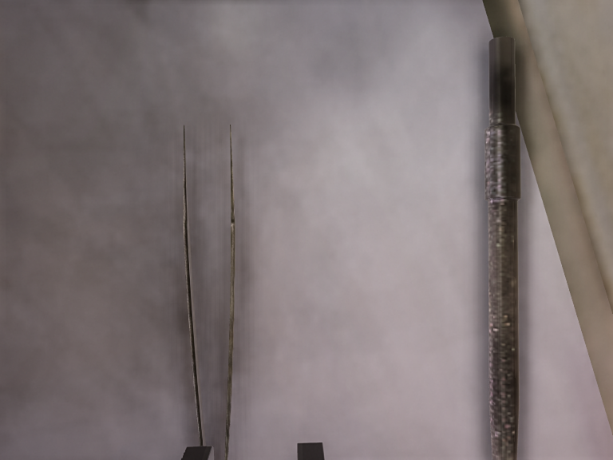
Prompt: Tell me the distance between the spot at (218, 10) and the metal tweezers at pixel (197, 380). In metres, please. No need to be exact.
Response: about 0.12 m

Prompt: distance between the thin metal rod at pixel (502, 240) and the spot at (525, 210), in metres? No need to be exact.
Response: about 0.02 m

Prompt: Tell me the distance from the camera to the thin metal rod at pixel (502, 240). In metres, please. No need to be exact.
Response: about 0.19 m

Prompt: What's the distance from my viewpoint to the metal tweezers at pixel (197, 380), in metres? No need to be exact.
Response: about 0.18 m

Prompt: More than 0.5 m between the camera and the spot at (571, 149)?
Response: no

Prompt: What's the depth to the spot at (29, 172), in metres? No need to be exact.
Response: about 0.19 m

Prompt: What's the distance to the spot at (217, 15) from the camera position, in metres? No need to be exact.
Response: about 0.20 m

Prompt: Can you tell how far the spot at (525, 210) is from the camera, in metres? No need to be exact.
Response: about 0.20 m

